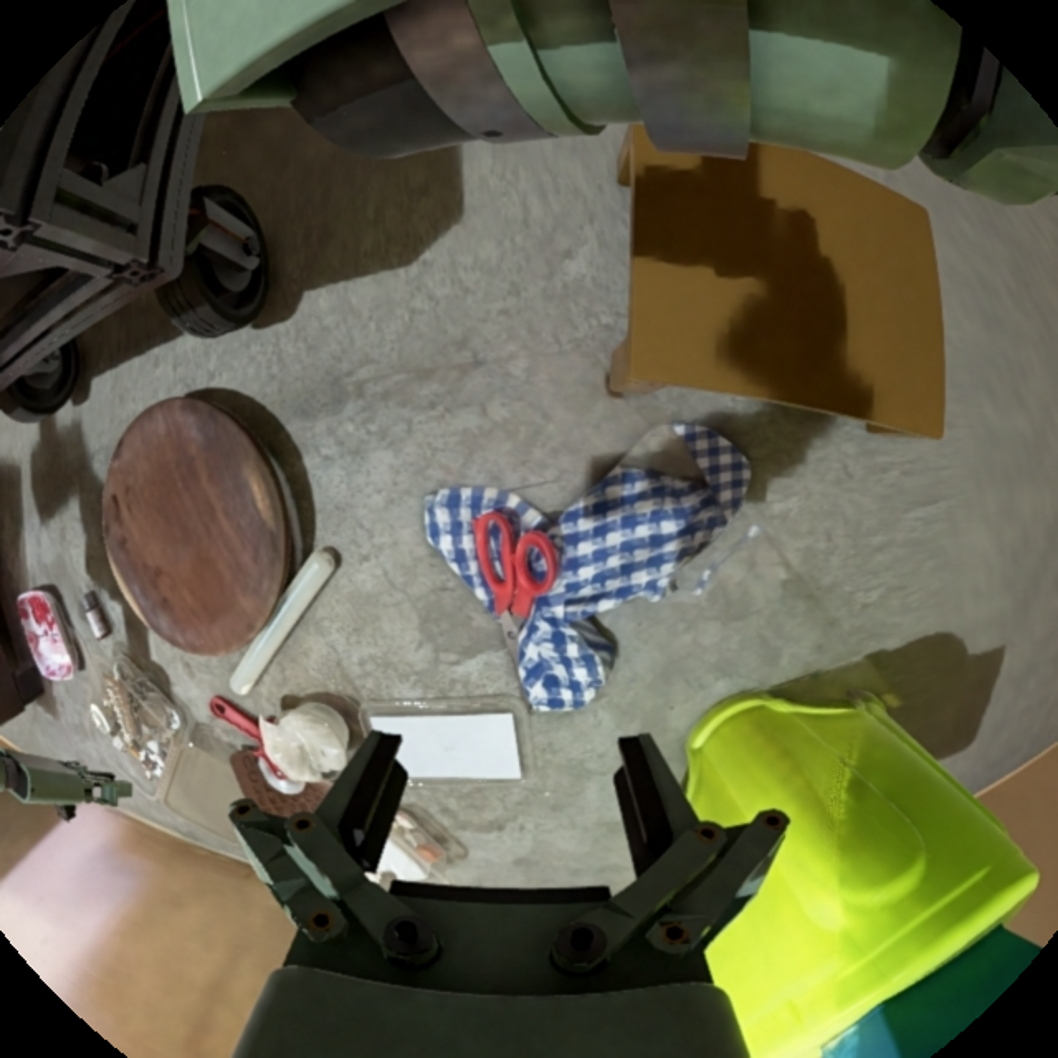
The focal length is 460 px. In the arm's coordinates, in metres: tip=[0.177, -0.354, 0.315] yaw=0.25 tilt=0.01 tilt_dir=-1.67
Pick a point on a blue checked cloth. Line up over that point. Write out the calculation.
Blue checked cloth: at (627, 546)
Going straight down, the gripper lands at: (521, 572)
Gap right in the picture ≈ 0.091 m
Gap up in the picture ≈ 0.023 m
Picture right, in the arm's axes = (cos(yaw), sin(yaw)) = (cos(0.25), sin(0.25)) = (0.969, 0.247)
Picture up, in the arm's axes = (-sin(yaw), cos(yaw)) = (-0.247, 0.969)
Move = gap right · picture right + gap up · picture up = 0.091 · (0.969, 0.247) + 0.023 · (-0.247, 0.969) = (0.082, 0.045) m
Target = tip + move = (0.177, -0.354) + (0.082, 0.045) = (0.259, -0.309) m
Length of the move = √(0.082² + 0.045²) = 0.094 m
Lined up to begin with (within 0.02 m)? 0.094 ≥ 0.02, so no
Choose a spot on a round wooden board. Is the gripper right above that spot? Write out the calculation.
Round wooden board: at (202, 481)
Going straight down, the gripper lands at: (521, 572)
Gap right in the picture ≈ -0.315 m
Gap up in the picture ≈ 0.087 m
Picture right, in the arm's axes = (cos(yaw), sin(yaw)) = (cos(0.25), sin(0.25)) = (0.969, 0.247)
Picture up, in the arm's axes = (-sin(yaw), cos(yaw)) = (-0.247, 0.969)
Move = gap right · picture right + gap up · picture up = -0.315 · (0.969, 0.247) + 0.087 · (-0.247, 0.969) = (-0.327, 0.006) m
Target = tip + move = (0.177, -0.354) + (-0.327, 0.006) = (-0.150, -0.348) m
Length of the move = √((-0.327)² + 0.006²) = 0.327 m
Lined up (within 0.02 m)? 0.327 ≥ 0.02, so no
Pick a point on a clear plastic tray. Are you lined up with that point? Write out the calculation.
Clear plastic tray: at (470, 706)
Going straight down, the gripper lands at: (521, 572)
Gap right in the picture ≈ -0.057 m
Gap up in the picture ≈ -0.163 m
Picture right, in the arm's axes = (cos(yaw), sin(yaw)) = (cos(0.25), sin(0.25)) = (0.969, 0.247)
Picture up, in the arm's axes = (-sin(yaw), cos(yaw)) = (-0.247, 0.969)
Move = gap right · picture right + gap up · picture up = -0.057 · (0.969, 0.247) + (-0.163) · (-0.247, 0.969) = (-0.015, -0.172) m
Target = tip + move = (0.177, -0.354) + (-0.015, -0.172) = (0.162, -0.526) m
Length of the move = √((-0.015)² + (-0.172)²) = 0.173 m
Lined up (within 0.02 m)? 0.173 ≥ 0.02, so no
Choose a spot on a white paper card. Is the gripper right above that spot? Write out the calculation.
White paper card: at (496, 748)
Going straight down, the gripper lands at: (521, 572)
Gap right in the picture ≈ -0.029 m
Gap up in the picture ≈ -0.215 m
Picture right, in the arm's axes = (cos(yaw), sin(yaw)) = (cos(0.25), sin(0.25)) = (0.969, 0.247)
Picture up, in the arm's axes = (-sin(yaw), cos(yaw)) = (-0.247, 0.969)
Move = gap right · picture right + gap up · picture up = -0.029 · (0.969, 0.247) + (-0.215) · (-0.247, 0.969) = (0.025, -0.215) m
Target = tip + move = (0.177, -0.354) + (0.025, -0.215) = (0.202, -0.569) m
Length of the move = √(0.025² + (-0.215)²) = 0.216 m
Lined up (within 0.02 m)? 0.216 ≥ 0.02, so no
